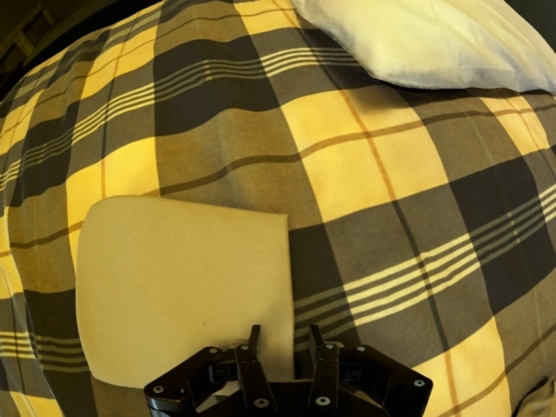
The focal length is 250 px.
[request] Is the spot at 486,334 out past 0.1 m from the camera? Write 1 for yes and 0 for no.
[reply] 1
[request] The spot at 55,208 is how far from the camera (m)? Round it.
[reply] roughly 0.24 m
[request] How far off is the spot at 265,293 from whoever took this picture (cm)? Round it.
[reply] roughly 19 cm
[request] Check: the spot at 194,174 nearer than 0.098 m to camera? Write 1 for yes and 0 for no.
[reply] 0
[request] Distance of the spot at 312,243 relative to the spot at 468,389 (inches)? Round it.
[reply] roughly 9 in
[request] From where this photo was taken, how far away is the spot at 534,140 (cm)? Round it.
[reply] roughly 24 cm
